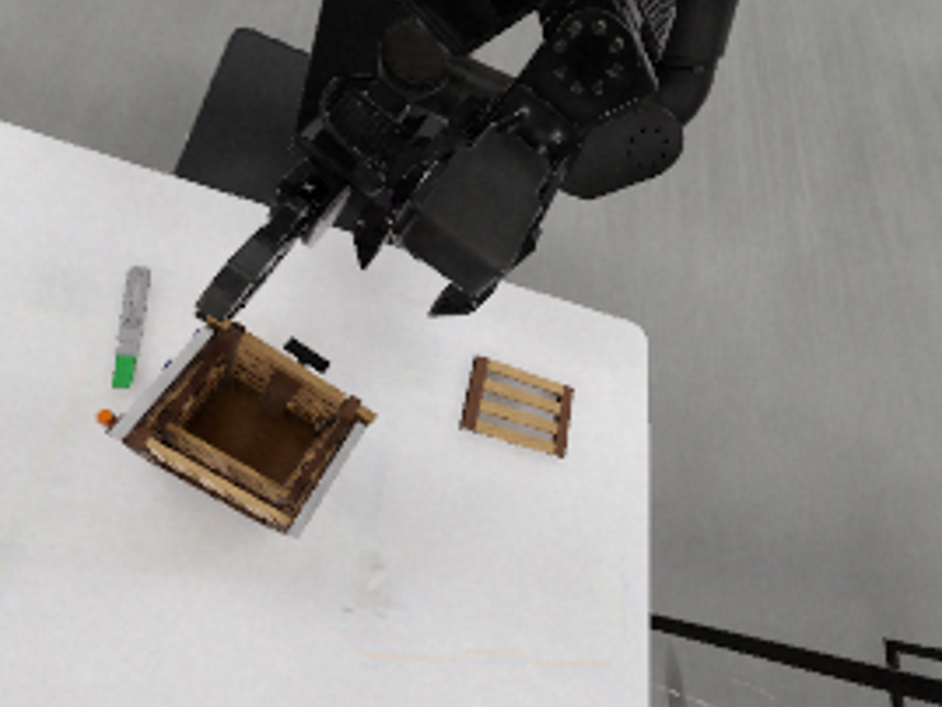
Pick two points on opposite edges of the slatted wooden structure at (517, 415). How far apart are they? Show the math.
True size ≈ 10.4 cm
Edges: (509, 443), (529, 374)
Apparent size = √((529 − 509)² + (443 − 374)²) = 72 px
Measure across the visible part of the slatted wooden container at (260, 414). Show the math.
True size ≈ 12.9 cm
Edges: (189, 379), (325, 456)
Apparent size = √((325 − 189)² + (456 − 379)²) = 156 px
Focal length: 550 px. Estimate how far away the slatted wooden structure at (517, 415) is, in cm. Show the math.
Distance = focal length × true size / apparent size = 550 × 10.4 / 72 = 79.4 cm
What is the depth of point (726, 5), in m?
0.53
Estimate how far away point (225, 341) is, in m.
0.46
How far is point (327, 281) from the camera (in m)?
0.73
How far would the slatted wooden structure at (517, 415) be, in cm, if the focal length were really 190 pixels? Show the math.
Distance = focal length × true size / apparent size = 190 × 10.4 / 72 = 27.4 cm
